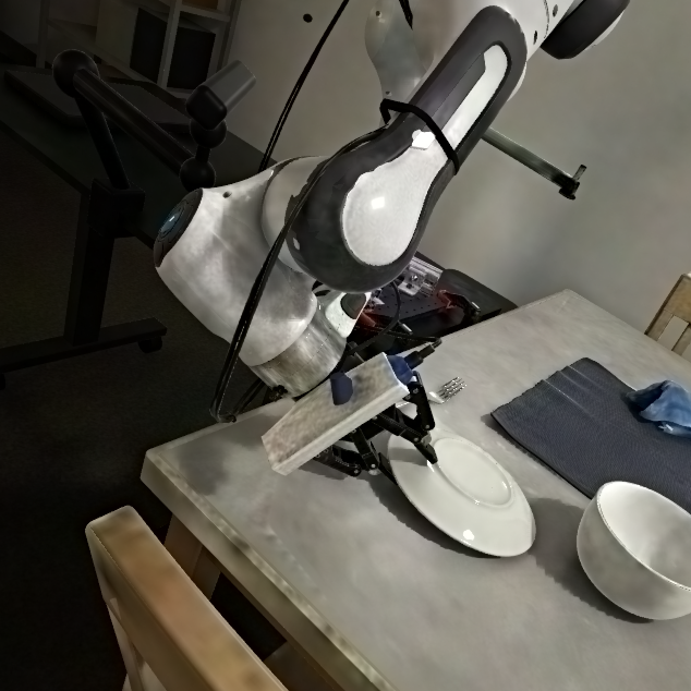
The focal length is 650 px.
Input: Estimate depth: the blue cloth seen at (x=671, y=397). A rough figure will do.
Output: 105 cm
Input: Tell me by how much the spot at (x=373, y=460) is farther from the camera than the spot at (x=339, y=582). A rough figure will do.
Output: 10 cm
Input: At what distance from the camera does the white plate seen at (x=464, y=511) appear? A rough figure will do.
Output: 65 cm
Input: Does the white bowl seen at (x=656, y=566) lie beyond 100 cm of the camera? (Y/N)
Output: N
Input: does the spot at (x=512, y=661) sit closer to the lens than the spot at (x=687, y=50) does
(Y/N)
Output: Y
